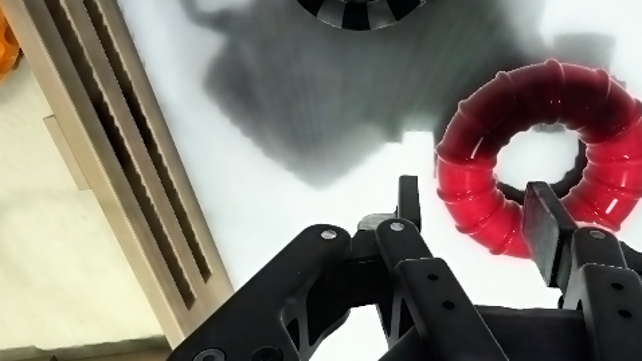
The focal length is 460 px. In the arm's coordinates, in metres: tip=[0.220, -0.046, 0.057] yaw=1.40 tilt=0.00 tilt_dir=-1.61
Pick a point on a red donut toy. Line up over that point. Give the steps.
Red donut toy: pixel (613, 152)
Going straight down, the gripper lands at: (460, 171)
Error right in the picture: about 0.063 m
Error up in the picture: about 0.011 m
Picture right, in the arm's axes = (cos(yaw), sin(yaw)) = (cos(1.40), sin(1.40)) = (0.170, 0.985)
Picture up, in the arm's axes = (-sin(yaw), cos(yaw)) = (-0.985, 0.170)
Move = error right * picture right + error up * picture up = 0.063 * (0.170, 0.985) + 0.011 * (-0.985, 0.170) = (0.000, 0.064) m
New position = tip + move = (0.220, -0.046) + (0.000, 0.064) = (0.220, 0.018) m
Distance to move = sqrt(0.000^2 + 0.064^2) = 0.064 m
Lined up already (within 0.02 m)? 0.064 >= 0.02, so no
